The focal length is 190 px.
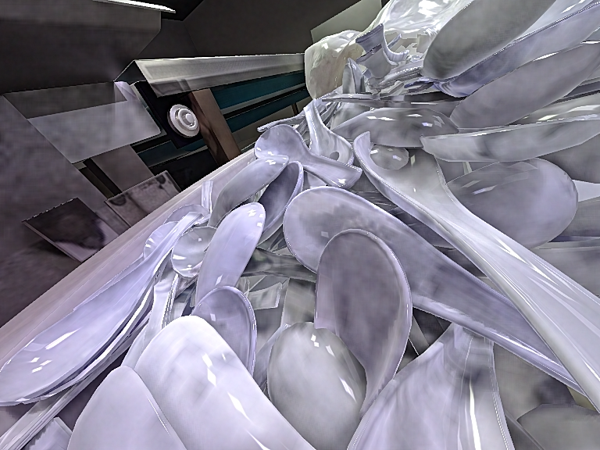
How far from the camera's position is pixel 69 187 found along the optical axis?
0.890ft

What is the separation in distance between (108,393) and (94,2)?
1.020ft

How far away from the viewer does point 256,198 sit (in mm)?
230

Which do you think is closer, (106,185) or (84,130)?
(84,130)

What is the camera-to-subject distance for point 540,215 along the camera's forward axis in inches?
2.73

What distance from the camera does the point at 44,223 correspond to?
232 millimetres

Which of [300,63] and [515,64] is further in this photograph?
[300,63]

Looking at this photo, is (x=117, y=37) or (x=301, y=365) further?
(x=117, y=37)

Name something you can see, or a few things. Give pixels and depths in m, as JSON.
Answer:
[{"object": "spoon", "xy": [376, 323], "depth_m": 0.065}]

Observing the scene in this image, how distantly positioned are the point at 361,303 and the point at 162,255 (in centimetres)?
13.9

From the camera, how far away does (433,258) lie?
6.4 centimetres

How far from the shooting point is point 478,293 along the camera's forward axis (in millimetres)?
58

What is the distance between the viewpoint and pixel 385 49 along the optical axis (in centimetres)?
12.2

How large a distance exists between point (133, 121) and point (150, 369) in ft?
1.428

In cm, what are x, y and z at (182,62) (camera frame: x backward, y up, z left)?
(-35.8, 30.6, 22.1)

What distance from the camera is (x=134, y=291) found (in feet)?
0.409

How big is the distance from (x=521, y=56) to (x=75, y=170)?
45.5 centimetres

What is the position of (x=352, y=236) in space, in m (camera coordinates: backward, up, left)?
(-0.065, -0.004, -0.018)
